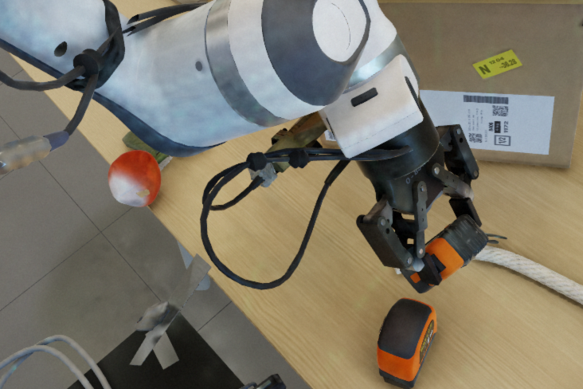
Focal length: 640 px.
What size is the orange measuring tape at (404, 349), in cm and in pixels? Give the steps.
True size ≈ 9.4 cm
Edge pixels: (387, 382), (419, 301)
Size in the image = √((419 − 387)² + (382 − 301)²) = 87 px
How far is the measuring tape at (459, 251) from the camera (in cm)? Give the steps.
True size ≈ 3.7 cm
Edge pixels: (450, 223), (473, 258)
Size in the image = √((473 − 450)² + (258 − 223)²) = 42 px
Distance from the camera = focal length × true size ÷ size in the image = 640 × 3.7 ÷ 42 = 56.4 cm
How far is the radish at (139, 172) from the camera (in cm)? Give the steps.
True size ≈ 6.9 cm
Edge pixels: (114, 161), (160, 182)
Size in the image = √((160 − 114)² + (182 − 161)²) = 51 px
Distance from the camera = focal length × true size ÷ size in the image = 640 × 6.9 ÷ 51 = 86.6 cm
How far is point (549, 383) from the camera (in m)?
0.648
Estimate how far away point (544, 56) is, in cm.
67.3
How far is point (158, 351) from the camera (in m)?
0.739
